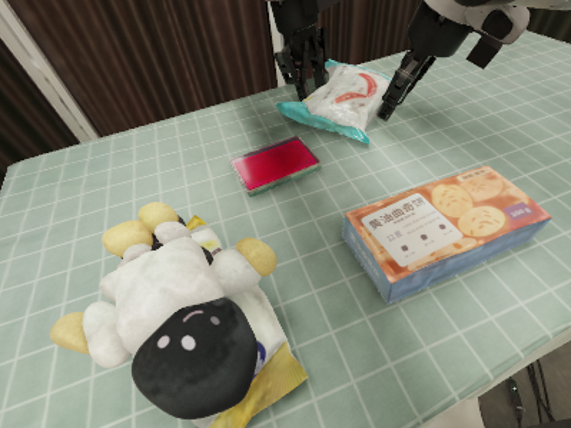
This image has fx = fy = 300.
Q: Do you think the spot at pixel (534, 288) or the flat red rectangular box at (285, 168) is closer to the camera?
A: the spot at pixel (534, 288)
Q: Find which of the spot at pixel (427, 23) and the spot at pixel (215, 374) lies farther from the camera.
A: the spot at pixel (427, 23)
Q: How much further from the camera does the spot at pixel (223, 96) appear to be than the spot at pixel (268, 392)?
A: 55.4 cm
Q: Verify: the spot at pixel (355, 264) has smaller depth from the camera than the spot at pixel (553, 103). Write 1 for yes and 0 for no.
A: 1
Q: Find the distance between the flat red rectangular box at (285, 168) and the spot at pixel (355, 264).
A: 18.1 cm
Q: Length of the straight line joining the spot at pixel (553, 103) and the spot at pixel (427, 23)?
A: 34.2 cm
